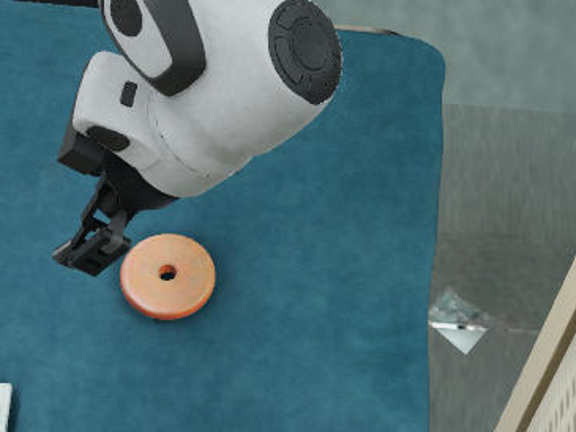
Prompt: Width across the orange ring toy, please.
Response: Somewhere near 9 cm.

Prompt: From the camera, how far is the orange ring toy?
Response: The camera is 124 cm from the orange ring toy.

